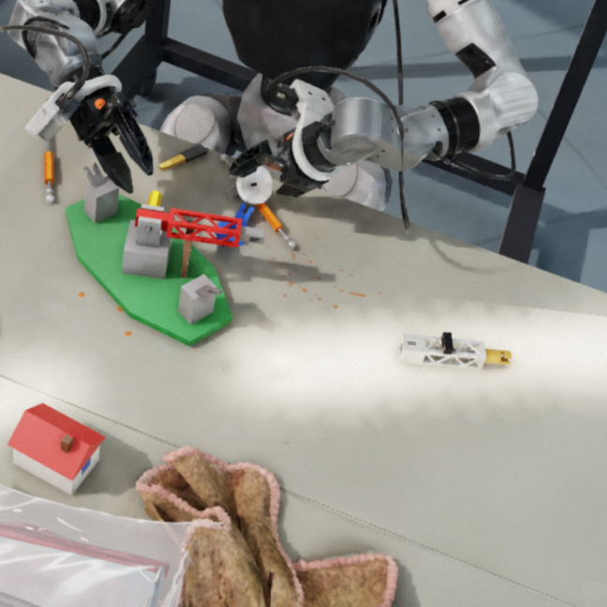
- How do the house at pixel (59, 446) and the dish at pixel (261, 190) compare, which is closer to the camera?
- The house.
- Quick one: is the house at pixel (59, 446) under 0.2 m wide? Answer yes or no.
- yes
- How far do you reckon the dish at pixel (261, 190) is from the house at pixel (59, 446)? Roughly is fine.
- I'd say 0.4 m.
